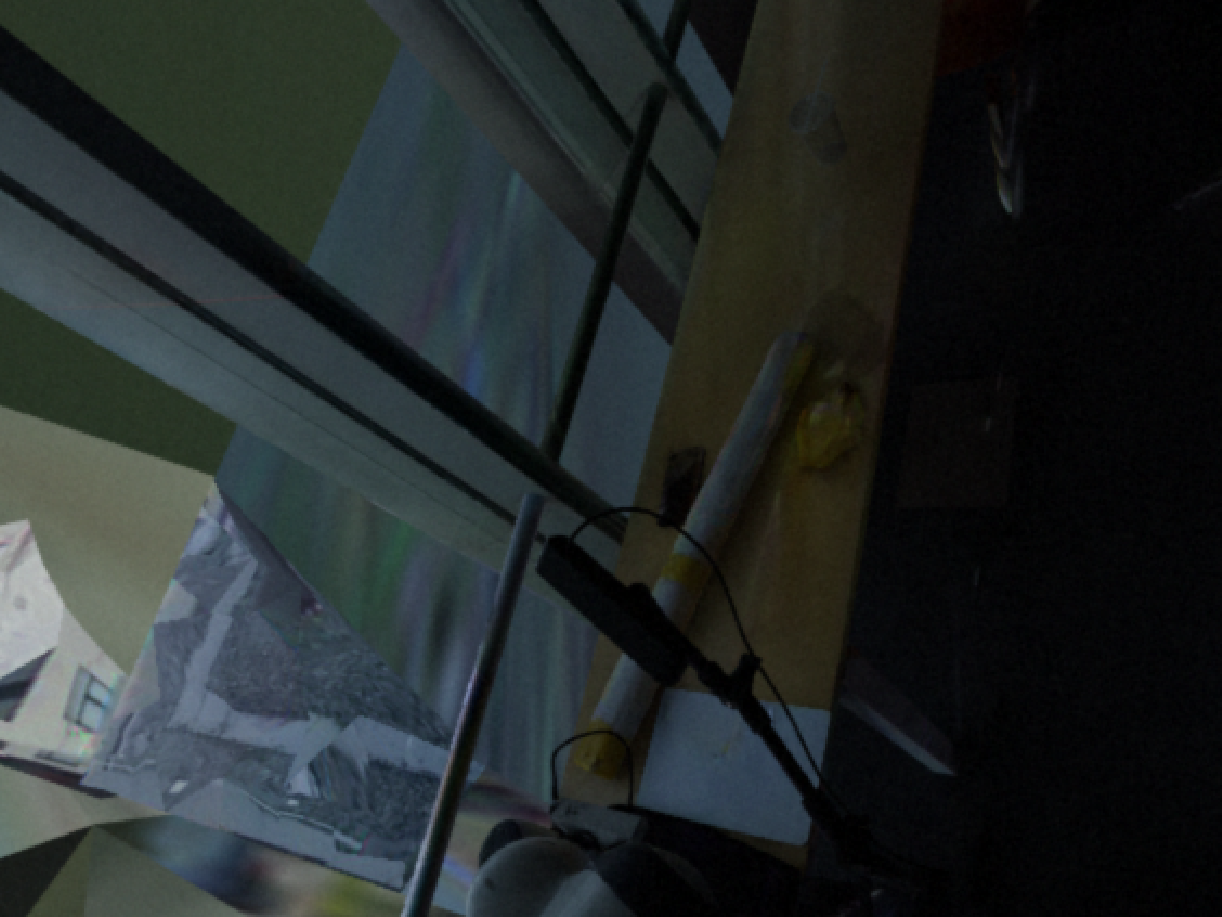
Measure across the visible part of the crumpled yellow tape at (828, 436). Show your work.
Real size ≈ 14.4 cm
Opposite edges: (799, 457), (860, 396)
Apparent size = √((860 - 799)² + (457 - 396)²) = 86 px
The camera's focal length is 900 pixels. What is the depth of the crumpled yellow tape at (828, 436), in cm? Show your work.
Distance from the camera = focal length · real size / apparent size = 900 · 14.4 / 86 = 150.7 cm
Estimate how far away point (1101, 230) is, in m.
2.203
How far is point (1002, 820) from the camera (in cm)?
179.1
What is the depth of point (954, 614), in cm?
201.1
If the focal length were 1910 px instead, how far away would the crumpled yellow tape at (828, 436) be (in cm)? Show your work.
Distance from the camera = focal length · real size / apparent size = 1910 · 14.4 / 86 = 319.8 cm
